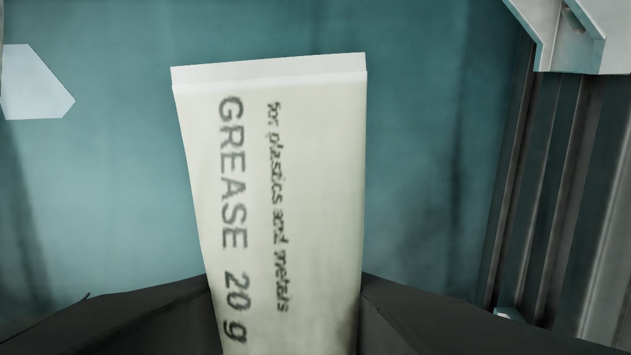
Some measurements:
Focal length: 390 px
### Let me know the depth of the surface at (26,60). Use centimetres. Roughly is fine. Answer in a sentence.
The distance from the camera to the surface at (26,60) is 9 cm.

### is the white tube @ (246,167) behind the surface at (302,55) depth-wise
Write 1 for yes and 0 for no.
0

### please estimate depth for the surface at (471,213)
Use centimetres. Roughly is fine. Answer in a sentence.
The distance between the lens and the surface at (471,213) is 11 cm.

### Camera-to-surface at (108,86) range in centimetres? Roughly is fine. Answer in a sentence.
The depth at the surface at (108,86) is 9 cm.

